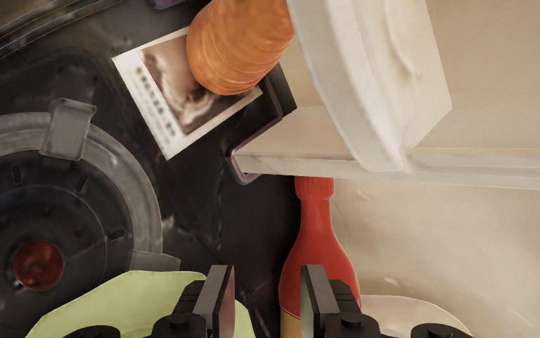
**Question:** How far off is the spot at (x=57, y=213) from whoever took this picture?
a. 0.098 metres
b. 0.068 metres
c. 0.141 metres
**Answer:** c

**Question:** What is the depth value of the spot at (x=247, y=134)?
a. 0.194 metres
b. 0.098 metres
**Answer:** a

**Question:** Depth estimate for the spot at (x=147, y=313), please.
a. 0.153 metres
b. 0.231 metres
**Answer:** a

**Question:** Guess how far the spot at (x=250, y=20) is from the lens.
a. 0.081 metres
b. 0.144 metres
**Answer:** b

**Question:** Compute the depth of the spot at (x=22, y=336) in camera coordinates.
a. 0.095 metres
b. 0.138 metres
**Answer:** b

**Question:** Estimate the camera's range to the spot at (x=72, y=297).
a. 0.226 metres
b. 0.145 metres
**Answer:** b

